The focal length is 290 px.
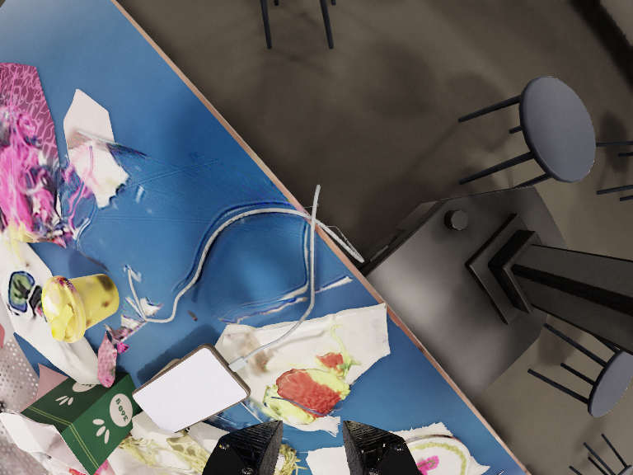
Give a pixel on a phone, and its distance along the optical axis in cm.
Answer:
(199, 384), 26.2 cm

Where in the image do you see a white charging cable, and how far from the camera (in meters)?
(311,263), 0.274 meters

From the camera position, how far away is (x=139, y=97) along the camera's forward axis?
27.9 cm

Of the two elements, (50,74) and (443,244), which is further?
(443,244)

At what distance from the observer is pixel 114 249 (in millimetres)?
294

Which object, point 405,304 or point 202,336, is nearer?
point 202,336

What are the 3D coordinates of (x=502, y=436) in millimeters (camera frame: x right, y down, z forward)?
(987, 1057, 1048)

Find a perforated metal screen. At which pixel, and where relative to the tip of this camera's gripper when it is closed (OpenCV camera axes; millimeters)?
(24, 358), offset (-576, 114, 158)

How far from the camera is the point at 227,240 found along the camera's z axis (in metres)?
0.285

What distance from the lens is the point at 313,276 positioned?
276 mm

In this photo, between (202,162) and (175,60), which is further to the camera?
(175,60)

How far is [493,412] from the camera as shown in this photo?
3.413 feet

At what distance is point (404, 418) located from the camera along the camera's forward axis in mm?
291

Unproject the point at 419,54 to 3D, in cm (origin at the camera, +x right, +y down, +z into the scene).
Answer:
(41.3, -73.8, 94.8)

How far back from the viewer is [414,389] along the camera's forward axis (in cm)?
28.7

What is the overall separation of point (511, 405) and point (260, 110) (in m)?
1.766

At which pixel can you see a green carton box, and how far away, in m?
[61,422], 0.180 m

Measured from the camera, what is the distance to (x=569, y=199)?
3.119ft

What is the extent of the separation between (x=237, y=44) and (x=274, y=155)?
53.1 centimetres

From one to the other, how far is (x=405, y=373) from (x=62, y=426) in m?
0.392

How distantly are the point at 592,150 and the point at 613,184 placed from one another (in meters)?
0.899
